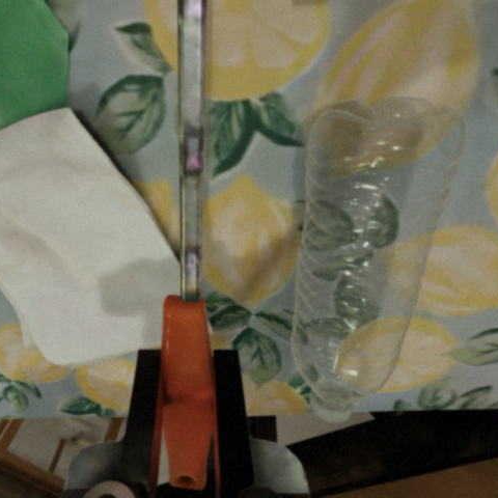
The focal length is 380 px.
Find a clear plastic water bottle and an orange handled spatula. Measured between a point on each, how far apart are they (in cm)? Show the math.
Clear plastic water bottle: at (370, 299), depth ≈ 17.6 cm
Orange handled spatula: at (196, 397), depth ≈ 11.4 cm
Offset in the image plane ≈ 8.4 cm
Depth offset = 17.6 − 11.4 = 6.2 cm
Distance = √(offset in the image plane² + depth offset²) = √(8.4² + 6.2²) = 10.4 cm
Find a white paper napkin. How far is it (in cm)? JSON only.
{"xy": [67, 246], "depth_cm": 24.2}
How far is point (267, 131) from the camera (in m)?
0.201
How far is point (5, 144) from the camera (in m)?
0.218
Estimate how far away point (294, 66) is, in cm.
18.3
